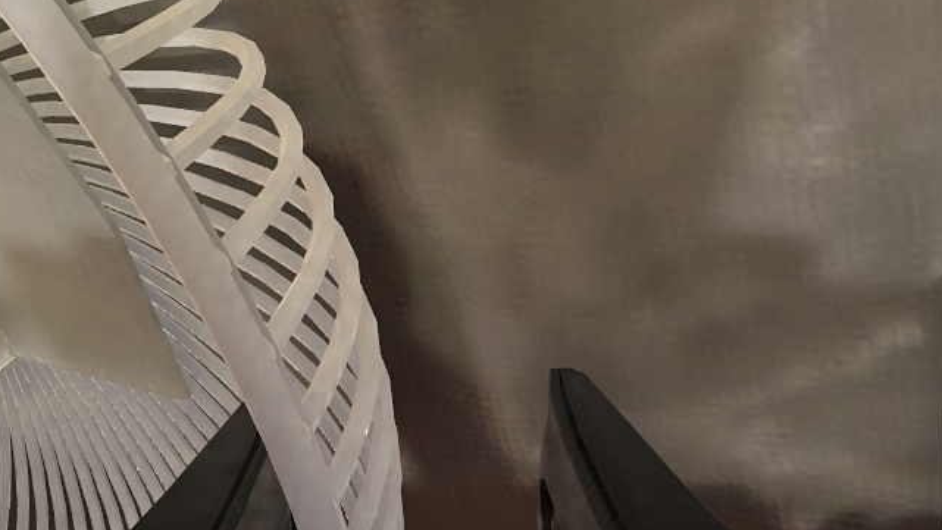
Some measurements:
Is the gripper going to be short of the point at column 53, row 107 even after moving 5.9 centimetres in the direction it points? Answer: No.
How far left or right of the fingertips is the point at column 53, row 107 (cm)? No need to be exact. Say it as you would aloud. Answer: Left five centimetres.
right shift needed to reach the point at column 281, row 281? Answer: No.
I want to know how far the point at column 281, row 281 is from the camera. Use cm. No need to be exact. Say it as you would aloud. Answer: Eleven centimetres.
Am I supposed to move up or down in my camera frame to point at the point at column 53, row 107? Answer: Up.
